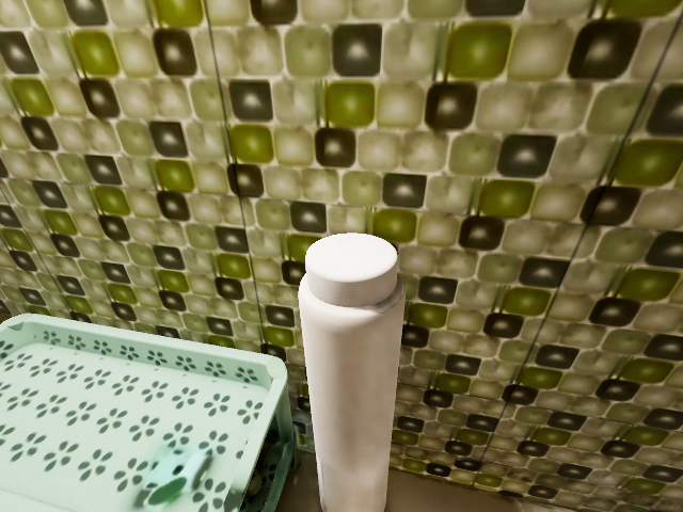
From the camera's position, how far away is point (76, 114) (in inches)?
9.74

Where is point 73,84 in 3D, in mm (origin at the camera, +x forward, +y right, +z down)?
(235, -201, -128)

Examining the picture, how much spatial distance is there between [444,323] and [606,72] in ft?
0.658

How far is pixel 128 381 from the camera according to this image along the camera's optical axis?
35.6cm

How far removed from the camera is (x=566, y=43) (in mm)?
167

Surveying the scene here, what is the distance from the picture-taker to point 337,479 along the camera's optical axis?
306 millimetres

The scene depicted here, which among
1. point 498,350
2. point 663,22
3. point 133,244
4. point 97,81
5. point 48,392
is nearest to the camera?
point 663,22

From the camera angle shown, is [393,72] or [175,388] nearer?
[393,72]

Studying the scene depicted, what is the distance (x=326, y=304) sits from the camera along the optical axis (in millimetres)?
209

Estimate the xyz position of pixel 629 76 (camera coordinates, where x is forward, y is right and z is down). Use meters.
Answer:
(0.168, 0.154, -0.097)

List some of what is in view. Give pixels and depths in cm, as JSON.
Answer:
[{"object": "white canister", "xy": [339, 341], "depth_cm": 21.2}]

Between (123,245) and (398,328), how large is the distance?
278 millimetres

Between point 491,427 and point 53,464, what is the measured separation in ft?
1.389

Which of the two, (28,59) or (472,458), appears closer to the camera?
(28,59)

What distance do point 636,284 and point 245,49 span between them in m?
0.313

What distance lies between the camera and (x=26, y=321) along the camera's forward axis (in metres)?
0.393

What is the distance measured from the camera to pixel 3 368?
371mm

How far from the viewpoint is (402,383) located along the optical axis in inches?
13.03
